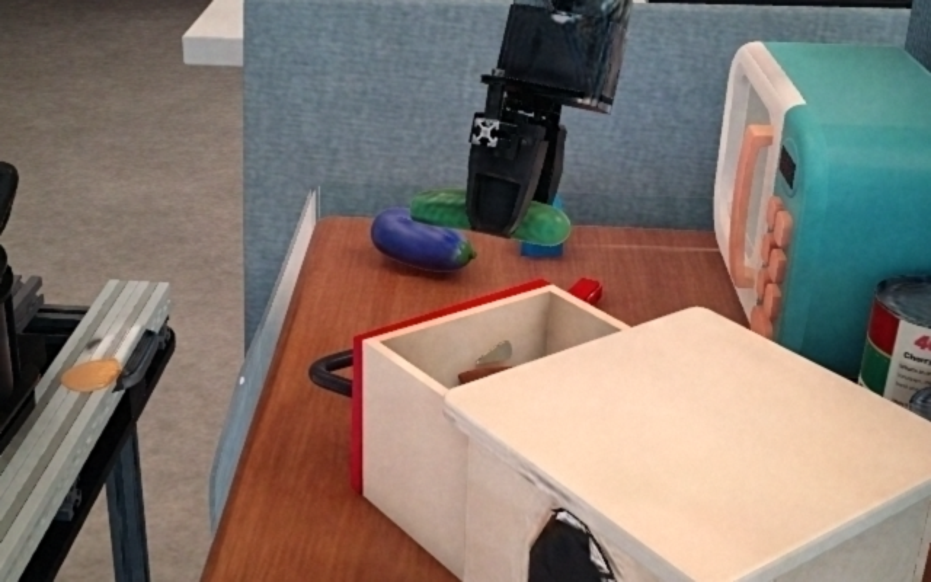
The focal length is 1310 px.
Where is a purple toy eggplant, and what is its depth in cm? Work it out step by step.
Location: (428, 245)
Opposite edges: (373, 221), (466, 264)
Span in pixels = √((466 - 373)² + (264 - 221)²) = 102 px
True span ≈ 7.0 cm
Depth = focal length × true span / span in pixels = 1310 × 7.0 / 102 = 89.9 cm
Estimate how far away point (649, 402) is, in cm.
52.1
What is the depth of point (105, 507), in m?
1.75
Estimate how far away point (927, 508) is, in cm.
50.9
